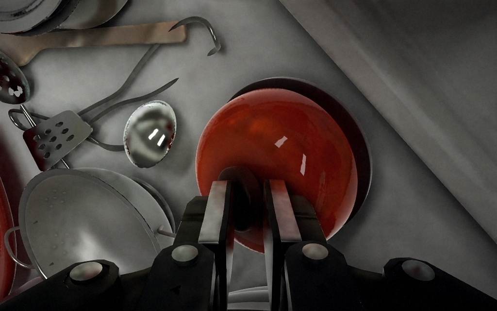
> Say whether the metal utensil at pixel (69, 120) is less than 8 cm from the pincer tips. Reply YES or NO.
NO
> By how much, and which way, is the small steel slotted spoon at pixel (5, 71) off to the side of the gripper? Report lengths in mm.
150 mm left
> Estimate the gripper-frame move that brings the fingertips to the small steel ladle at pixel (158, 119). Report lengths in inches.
1.8 in left / 0.6 in up / 2.5 in forward
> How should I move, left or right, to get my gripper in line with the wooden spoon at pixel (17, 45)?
left
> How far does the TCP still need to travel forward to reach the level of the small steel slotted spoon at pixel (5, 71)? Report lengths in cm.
11.6 cm
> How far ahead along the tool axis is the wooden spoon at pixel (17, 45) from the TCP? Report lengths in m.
0.109 m
